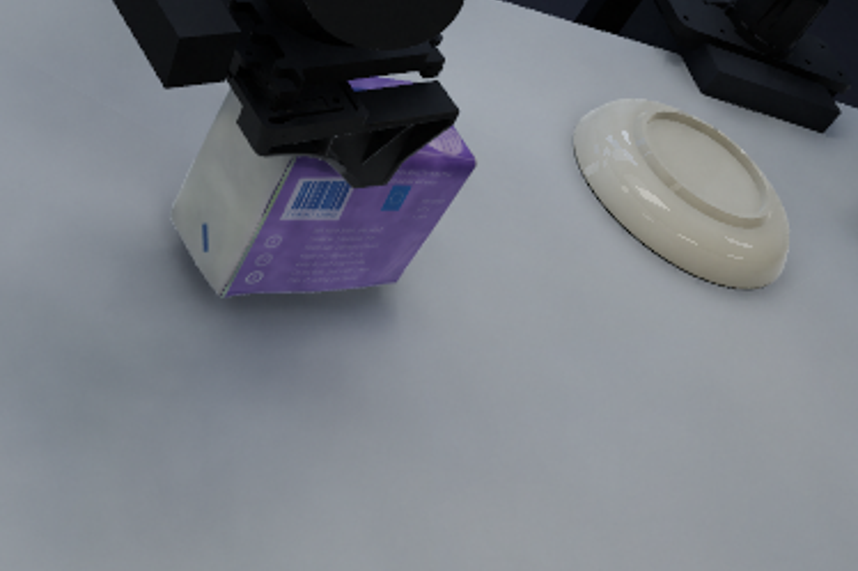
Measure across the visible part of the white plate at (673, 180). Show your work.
Physical span ≈ 17.3 cm
Edges: (601, 107), (775, 280)
Span in the image = √((775 − 601)² + (280 − 107)²) = 245 px
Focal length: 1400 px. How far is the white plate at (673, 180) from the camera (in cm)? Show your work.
Depth = focal length × physical span ÷ span in the image = 1400 × 17.3 ÷ 245 = 98.9 cm
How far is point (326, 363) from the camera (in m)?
0.71
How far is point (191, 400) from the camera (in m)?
0.64
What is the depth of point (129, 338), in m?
0.65
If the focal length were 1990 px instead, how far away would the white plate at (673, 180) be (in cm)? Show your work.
Depth = focal length × physical span ÷ span in the image = 1990 × 17.3 ÷ 245 = 140.5 cm
